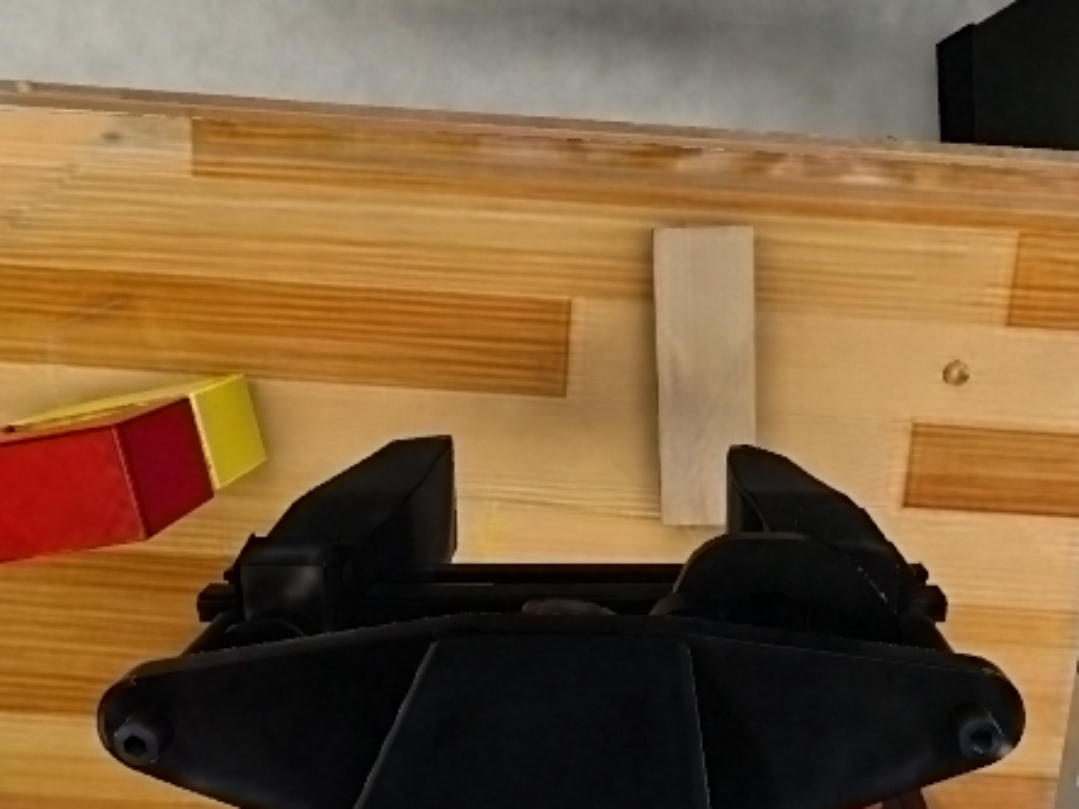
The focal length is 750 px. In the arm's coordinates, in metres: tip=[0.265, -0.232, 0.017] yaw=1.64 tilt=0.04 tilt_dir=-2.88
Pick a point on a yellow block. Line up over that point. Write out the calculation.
Yellow block: pixel (234, 428)
Where the gripper would land: (610, 389)
Error right in the picture: about -0.113 m
Error up in the picture: about -0.008 m
Picture right, in the arm's axes = (cos(yaw), sin(yaw)) = (cos(1.64), sin(1.64)) = (-0.069, 0.998)
Picture up, in the arm's axes = (-sin(yaw), cos(yaw)) = (-0.998, -0.069)
Move = error right * picture right + error up * picture up = -0.113 * (-0.069, 0.998) + (-0.008) * (-0.998, -0.069) = (0.016, -0.112) m
Target = tip + move = (0.265, -0.232) + (0.016, -0.112) = (0.281, -0.344) m
Length of the move = sqrt(0.016^2 + (-0.112)^2) = 0.113 m
Already lined up (within 0.02 m)? 0.113 >= 0.02, so no
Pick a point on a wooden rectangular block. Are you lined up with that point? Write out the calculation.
Wooden rectangular block: pixel (698, 309)
Where the gripper would land: (610, 389)
Error right in the picture: about 0.026 m
Error up in the picture: about 0.026 m
Picture right, in the arm's axes = (cos(yaw), sin(yaw)) = (cos(1.64), sin(1.64)) = (-0.069, 0.998)
Picture up, in the arm's axes = (-sin(yaw), cos(yaw)) = (-0.998, -0.069)
Move = error right * picture right + error up * picture up = 0.026 * (-0.069, 0.998) + 0.026 * (-0.998, -0.069) = (-0.028, 0.024) m
Target = tip + move = (0.265, -0.232) + (-0.028, 0.024) = (0.237, -0.208) m
Length of the move = sqrt((-0.028)^2 + 0.024^2) = 0.037 m
Lined up (within 0.02 m)? 0.037 >= 0.02, so no
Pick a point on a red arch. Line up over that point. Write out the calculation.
Red arch: pixel (52, 482)
Where the gripper would land: (610, 389)
Error right in the picture: about -0.131 m
Error up in the picture: about -0.009 m
Picture right, in the arm's axes = (cos(yaw), sin(yaw)) = (cos(1.64), sin(1.64)) = (-0.069, 0.998)
Picture up, in the arm's axes = (-sin(yaw), cos(yaw)) = (-0.998, -0.069)
Move = error right * picture right + error up * picture up = -0.131 * (-0.069, 0.998) + (-0.009) * (-0.998, -0.069) = (0.018, -0.130) m
Target = tip + move = (0.265, -0.232) + (0.018, -0.130) = (0.283, -0.362) m
Length of the move = sqrt(0.018^2 + (-0.130)^2) = 0.131 m
Already lined up (within 0.02 m)? 0.131 >= 0.02, so no
